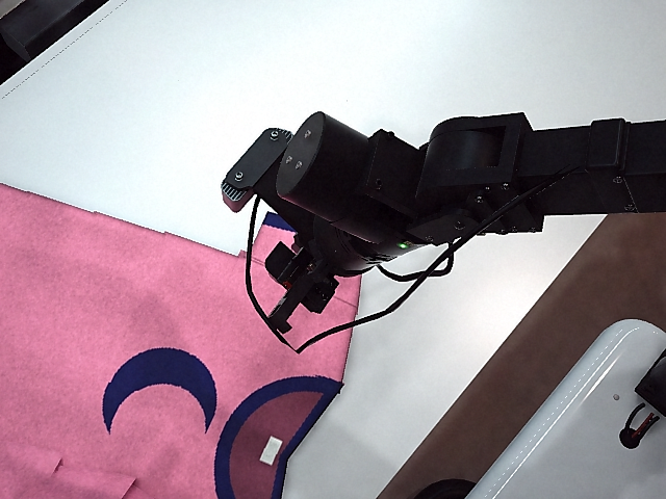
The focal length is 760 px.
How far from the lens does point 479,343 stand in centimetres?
73.0

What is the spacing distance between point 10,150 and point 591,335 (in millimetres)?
1173

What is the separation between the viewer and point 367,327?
729mm

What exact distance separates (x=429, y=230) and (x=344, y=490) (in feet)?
1.009

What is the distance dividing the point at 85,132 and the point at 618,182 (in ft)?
1.853

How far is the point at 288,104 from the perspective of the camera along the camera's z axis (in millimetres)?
811

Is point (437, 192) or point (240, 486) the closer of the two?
point (437, 192)

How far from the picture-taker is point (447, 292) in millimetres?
747

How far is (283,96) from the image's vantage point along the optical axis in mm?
814

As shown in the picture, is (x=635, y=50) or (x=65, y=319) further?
(x=635, y=50)

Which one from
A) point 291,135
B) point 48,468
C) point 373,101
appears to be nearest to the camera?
point 291,135

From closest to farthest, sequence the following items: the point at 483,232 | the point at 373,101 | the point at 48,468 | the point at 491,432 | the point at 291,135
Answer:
1. the point at 483,232
2. the point at 291,135
3. the point at 48,468
4. the point at 373,101
5. the point at 491,432

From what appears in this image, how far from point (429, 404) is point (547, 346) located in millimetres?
884

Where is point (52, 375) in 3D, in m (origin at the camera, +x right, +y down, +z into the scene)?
(-0.254, 0.114, 0.688)

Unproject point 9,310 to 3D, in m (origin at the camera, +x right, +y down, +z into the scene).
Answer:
(-0.300, 0.057, 0.707)

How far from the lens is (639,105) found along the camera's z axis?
83.9cm

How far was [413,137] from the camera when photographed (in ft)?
2.646

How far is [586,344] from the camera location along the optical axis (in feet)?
5.010

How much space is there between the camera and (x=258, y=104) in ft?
2.654

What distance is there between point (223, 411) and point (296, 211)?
22.4 cm

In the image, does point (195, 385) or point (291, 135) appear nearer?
point (291, 135)

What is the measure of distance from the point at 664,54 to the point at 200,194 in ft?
1.793

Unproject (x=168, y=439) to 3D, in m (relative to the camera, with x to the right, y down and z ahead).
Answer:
(-0.146, 0.168, 0.674)
